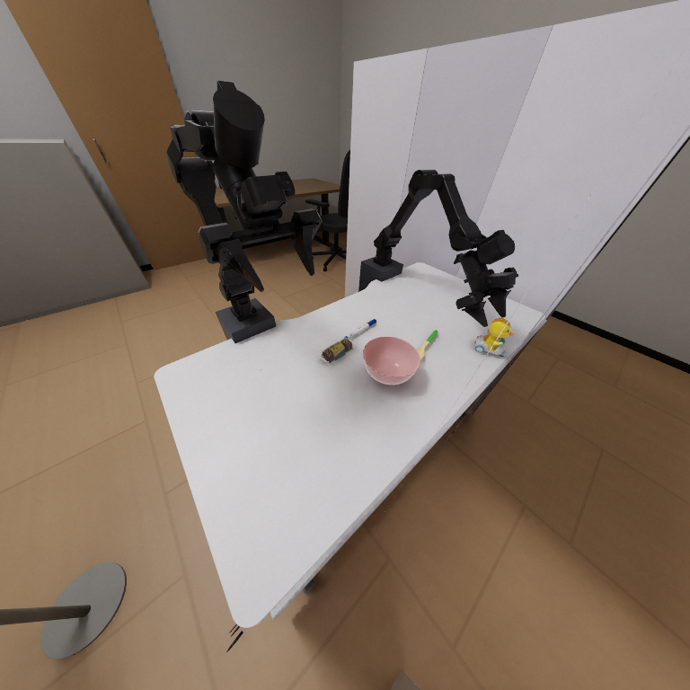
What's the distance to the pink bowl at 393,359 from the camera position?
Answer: 674 millimeters
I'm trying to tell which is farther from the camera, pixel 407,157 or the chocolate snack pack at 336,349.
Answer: pixel 407,157
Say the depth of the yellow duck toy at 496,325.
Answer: 660 millimeters
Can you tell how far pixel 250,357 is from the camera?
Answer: 681 millimeters
